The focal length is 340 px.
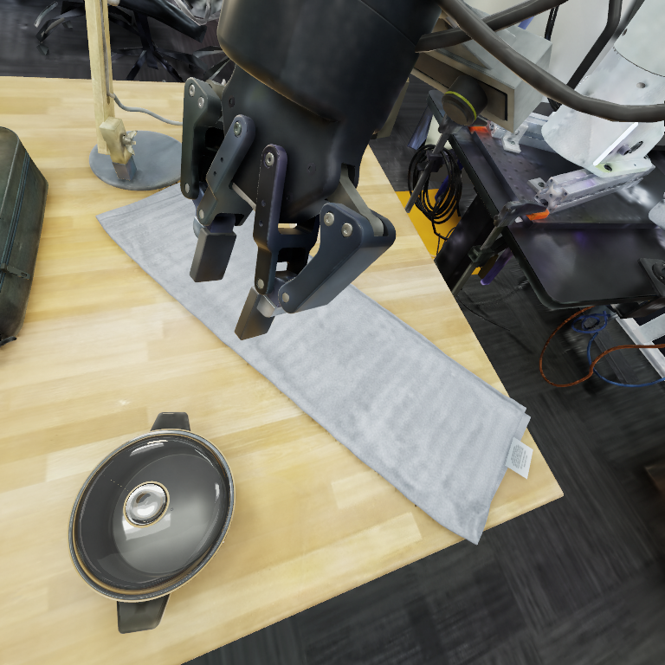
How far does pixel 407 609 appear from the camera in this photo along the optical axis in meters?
0.930

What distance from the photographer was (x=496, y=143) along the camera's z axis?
69.3 centimetres

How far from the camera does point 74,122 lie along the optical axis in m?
0.577

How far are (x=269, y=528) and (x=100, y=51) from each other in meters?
0.610

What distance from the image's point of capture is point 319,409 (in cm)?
39.5

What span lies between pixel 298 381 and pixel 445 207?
24.31 inches

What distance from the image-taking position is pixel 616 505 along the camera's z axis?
3.878 feet

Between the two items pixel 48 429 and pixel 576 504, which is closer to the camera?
pixel 48 429

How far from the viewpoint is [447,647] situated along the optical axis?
0.904m

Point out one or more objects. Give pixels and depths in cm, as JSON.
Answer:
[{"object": "grey pot", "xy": [136, 613], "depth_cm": 24.7}, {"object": "desk lamp", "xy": [151, 164], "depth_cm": 54.6}]

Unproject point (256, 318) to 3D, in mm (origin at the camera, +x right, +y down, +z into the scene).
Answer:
(-43, -8, 192)

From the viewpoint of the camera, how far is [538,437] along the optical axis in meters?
1.258

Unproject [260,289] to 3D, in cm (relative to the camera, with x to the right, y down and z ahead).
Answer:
(-3.7, -2.2, 17.2)

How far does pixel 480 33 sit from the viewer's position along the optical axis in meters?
0.105

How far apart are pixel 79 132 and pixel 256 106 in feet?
2.034

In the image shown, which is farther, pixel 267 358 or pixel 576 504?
pixel 576 504

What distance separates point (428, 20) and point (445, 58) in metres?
0.058
